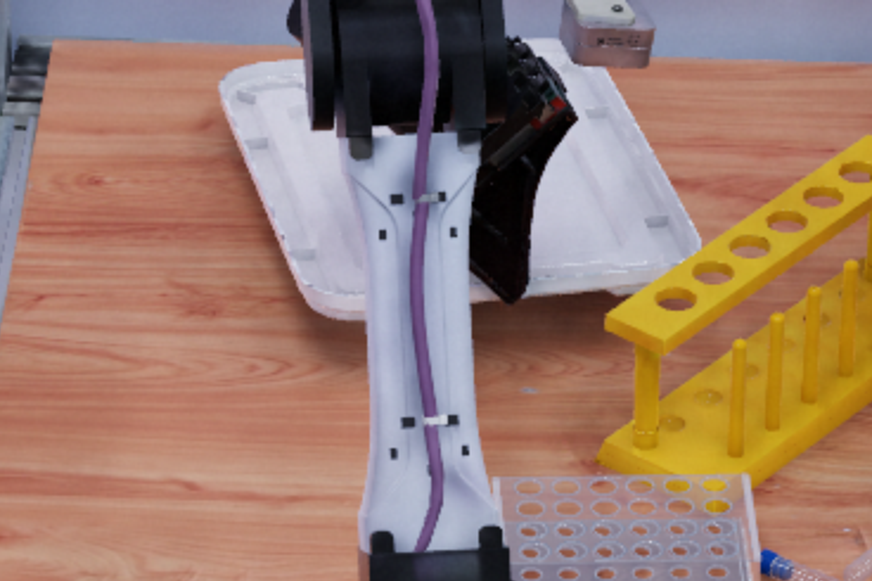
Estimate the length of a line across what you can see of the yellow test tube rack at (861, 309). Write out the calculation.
Real size ≈ 12.0 cm
Edge pixels: (707, 244), (834, 429)
Size in pixels = sqrt((834 - 707)^2 + (429 - 244)^2) = 224 px
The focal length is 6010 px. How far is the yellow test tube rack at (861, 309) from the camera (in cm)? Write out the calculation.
Distance = focal length * real size / size in pixels = 6010 * 12.0 / 224 = 322.0 cm
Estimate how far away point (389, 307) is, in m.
2.788
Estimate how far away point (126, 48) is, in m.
3.506
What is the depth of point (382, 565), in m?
2.787
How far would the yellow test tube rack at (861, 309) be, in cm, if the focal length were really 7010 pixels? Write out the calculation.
Distance = focal length * real size / size in pixels = 7010 * 12.0 / 224 = 375.5 cm
